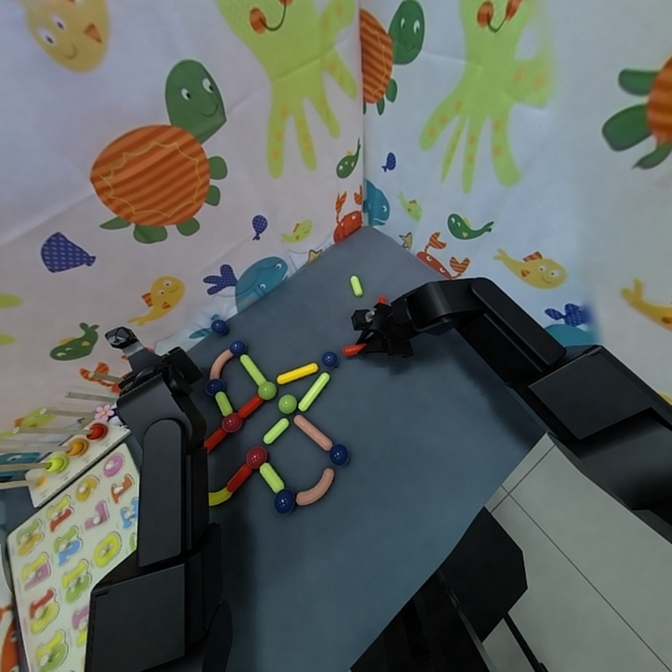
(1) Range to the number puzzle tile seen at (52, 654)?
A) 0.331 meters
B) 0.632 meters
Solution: A
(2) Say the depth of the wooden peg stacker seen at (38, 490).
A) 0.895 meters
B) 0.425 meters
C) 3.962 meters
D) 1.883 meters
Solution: B
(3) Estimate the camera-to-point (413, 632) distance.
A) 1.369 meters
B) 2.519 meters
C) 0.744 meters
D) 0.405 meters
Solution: D
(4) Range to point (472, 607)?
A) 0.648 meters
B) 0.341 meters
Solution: A
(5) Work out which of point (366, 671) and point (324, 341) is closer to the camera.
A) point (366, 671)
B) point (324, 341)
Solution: B
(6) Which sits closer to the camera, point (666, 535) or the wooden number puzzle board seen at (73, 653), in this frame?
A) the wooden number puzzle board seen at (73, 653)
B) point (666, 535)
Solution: B
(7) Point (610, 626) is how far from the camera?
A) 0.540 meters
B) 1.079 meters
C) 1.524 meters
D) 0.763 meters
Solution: D
